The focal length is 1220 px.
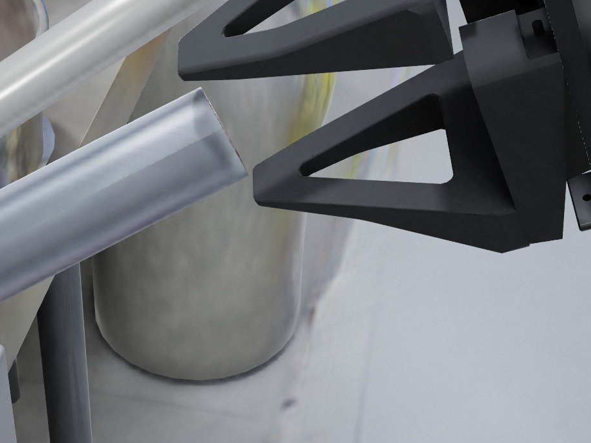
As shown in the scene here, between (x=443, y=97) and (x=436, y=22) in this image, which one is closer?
(x=436, y=22)

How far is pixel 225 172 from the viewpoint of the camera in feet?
1.107

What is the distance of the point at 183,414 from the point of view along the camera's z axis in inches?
57.13

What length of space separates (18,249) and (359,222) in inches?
56.08

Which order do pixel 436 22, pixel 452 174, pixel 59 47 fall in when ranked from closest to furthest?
pixel 436 22 → pixel 59 47 → pixel 452 174

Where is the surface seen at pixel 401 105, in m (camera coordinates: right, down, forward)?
(0.032, -0.035, 0.367)

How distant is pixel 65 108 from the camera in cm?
58.1

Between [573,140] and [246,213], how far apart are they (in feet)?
3.350

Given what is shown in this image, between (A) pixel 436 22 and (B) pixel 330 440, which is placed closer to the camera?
(A) pixel 436 22

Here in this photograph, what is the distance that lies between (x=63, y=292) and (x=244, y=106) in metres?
0.418

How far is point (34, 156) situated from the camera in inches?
19.54

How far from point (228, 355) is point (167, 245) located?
18.8 cm

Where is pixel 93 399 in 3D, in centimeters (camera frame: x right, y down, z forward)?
(-24.3, 21.5, 146.0)

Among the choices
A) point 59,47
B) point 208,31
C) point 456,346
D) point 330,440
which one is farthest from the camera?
point 456,346

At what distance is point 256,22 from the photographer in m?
0.326

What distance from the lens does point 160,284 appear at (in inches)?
54.35

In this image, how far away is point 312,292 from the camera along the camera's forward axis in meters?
1.629

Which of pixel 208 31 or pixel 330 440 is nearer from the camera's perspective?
pixel 208 31

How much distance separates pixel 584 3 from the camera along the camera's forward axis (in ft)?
0.969

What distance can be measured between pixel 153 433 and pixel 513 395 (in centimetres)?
44.4

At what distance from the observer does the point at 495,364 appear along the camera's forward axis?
1.548m

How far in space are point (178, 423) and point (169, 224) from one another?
0.266 m

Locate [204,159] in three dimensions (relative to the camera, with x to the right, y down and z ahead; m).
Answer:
(-0.025, -0.017, 0.334)
